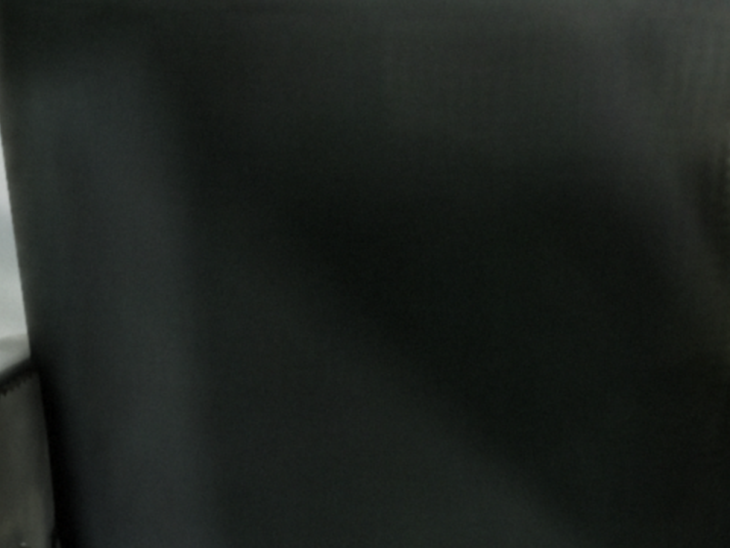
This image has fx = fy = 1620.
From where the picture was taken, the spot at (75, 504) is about 8.6 centimetres away.
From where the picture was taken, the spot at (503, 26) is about 7.2 centimetres away.
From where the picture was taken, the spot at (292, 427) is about 8.1 centimetres away.
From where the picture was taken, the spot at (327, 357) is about 7.9 centimetres away.
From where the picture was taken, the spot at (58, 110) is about 7.6 centimetres away.
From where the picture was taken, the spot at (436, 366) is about 7.9 centimetres away.
